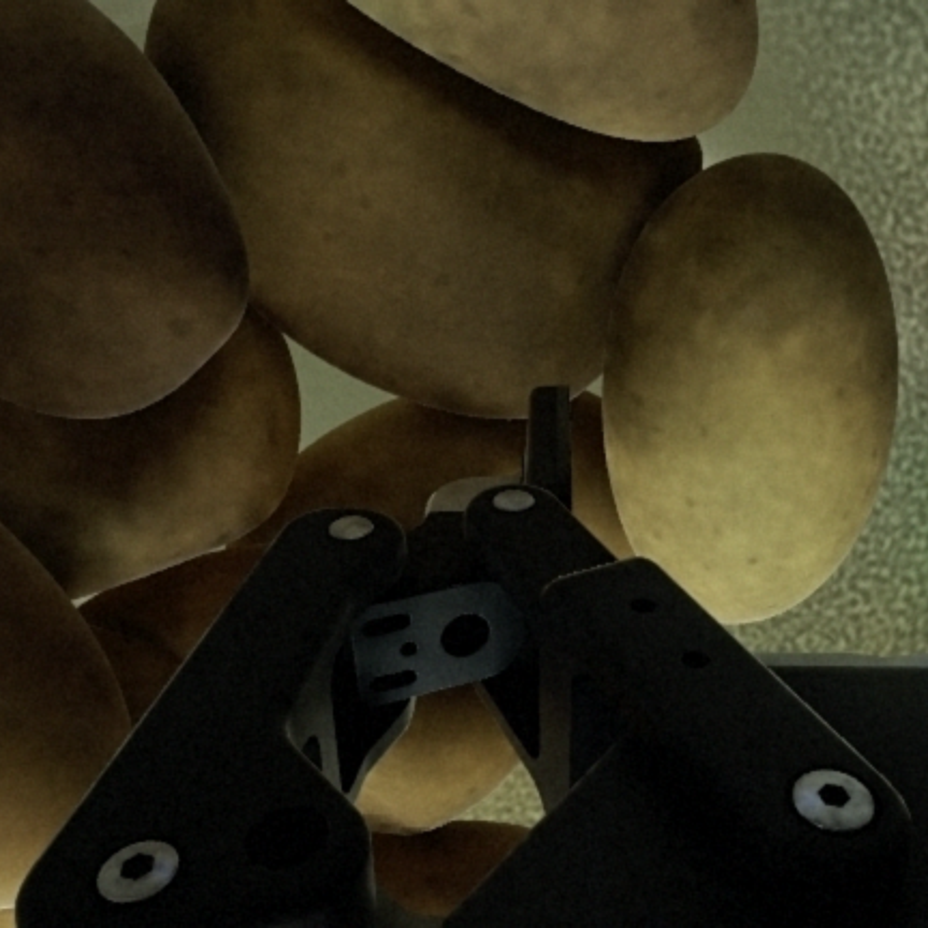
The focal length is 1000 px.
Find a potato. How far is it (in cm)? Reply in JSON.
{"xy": [731, 503], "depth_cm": 16.5}
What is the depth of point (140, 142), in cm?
12.1
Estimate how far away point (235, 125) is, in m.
0.145
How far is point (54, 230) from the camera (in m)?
0.117
